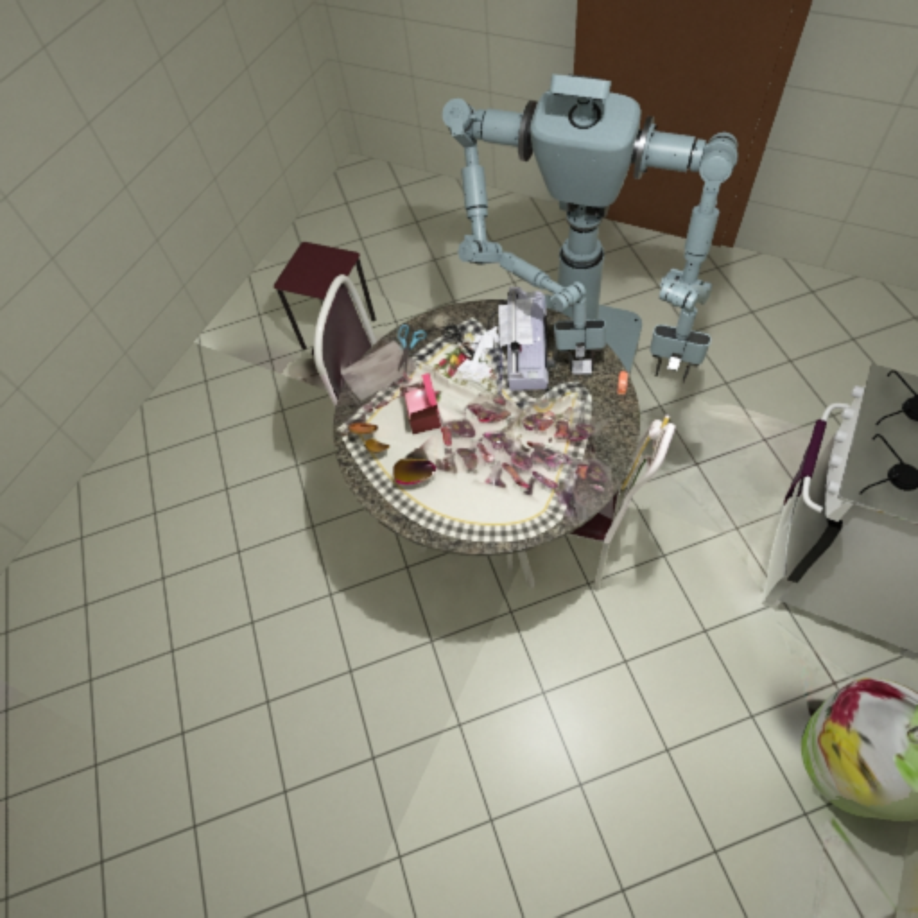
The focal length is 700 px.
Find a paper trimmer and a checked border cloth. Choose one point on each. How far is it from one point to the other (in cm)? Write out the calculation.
Paper trimmer: at (522, 363), depth ~ 232.1 cm
Checked border cloth: at (476, 506), depth ~ 213.4 cm
Gap across the image ~ 48.8 cm
Depth gap = 232.1 - 213.4 = 18.7 cm
Distance = sqrt(gap across the image**2 + depth gap**2) = sqrt(48.8**2 + 18.7**2) = 52.3 cm
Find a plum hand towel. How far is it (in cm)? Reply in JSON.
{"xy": [816, 433], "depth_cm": 222.5}
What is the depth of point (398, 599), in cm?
282.3
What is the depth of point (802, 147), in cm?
308.5
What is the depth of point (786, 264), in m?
3.555
